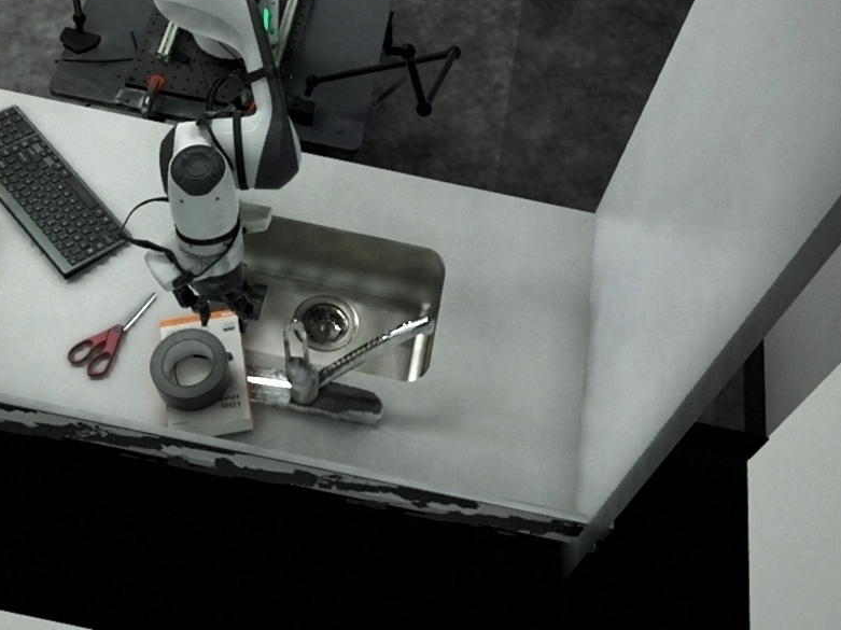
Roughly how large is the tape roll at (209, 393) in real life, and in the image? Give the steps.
Actual span ≈ 12.7 cm
Opposite edges: (172, 332), (209, 406)
Span in the image = √((209 − 172)² + (406 − 332)²) = 83 px
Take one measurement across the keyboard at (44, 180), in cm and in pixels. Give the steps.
Actual span ≈ 14.0 cm
Opposite edges: (8, 211), (67, 162)
Span in the image = √((67 − 8)² + (211 − 162)²) = 77 px
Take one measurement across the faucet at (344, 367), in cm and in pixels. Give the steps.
Actual span ≈ 25.1 cm
Opposite edges: (293, 397), (433, 318)
Span in the image = √((433 − 293)² + (397 − 318)²) = 161 px
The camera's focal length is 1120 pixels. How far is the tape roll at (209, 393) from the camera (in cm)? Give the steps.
Depth = focal length × actual span / span in the image = 1120 × 12.7 / 83 = 171.4 cm
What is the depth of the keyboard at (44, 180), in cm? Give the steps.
Depth = focal length × actual span / span in the image = 1120 × 14.0 / 77 = 203.6 cm
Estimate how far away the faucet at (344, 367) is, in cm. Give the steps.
Depth = focal length × actual span / span in the image = 1120 × 25.1 / 161 = 174.6 cm
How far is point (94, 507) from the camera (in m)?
2.484
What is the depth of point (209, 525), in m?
2.446
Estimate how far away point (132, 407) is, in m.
1.743
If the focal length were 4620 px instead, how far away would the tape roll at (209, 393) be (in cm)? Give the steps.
Depth = focal length × actual span / span in the image = 4620 × 12.7 / 83 = 706.9 cm
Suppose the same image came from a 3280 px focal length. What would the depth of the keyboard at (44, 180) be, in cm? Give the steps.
Depth = focal length × actual span / span in the image = 3280 × 14.0 / 77 = 596.4 cm
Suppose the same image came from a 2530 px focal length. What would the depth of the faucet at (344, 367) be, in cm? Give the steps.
Depth = focal length × actual span / span in the image = 2530 × 25.1 / 161 = 394.4 cm
